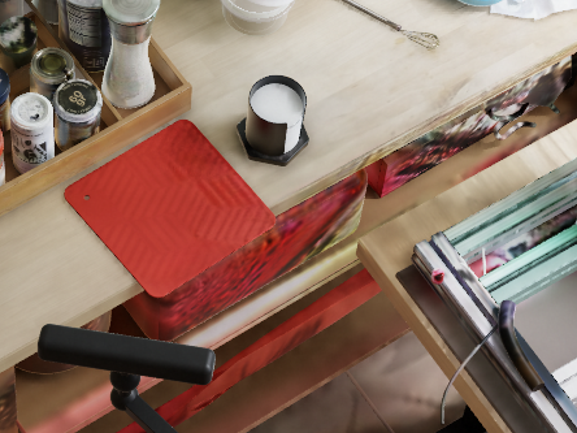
- Along the viewing direction, how far away is the black holder at (x=263, y=144)?
- 9.1ft.
- What depth would a depth sensor at the camera report for the red mat at (x=182, y=189)?
- 9.1ft.
- dist the white spice shaker at (x=26, y=124) to the spot at pixel (x=44, y=152)?
- 0.2ft.
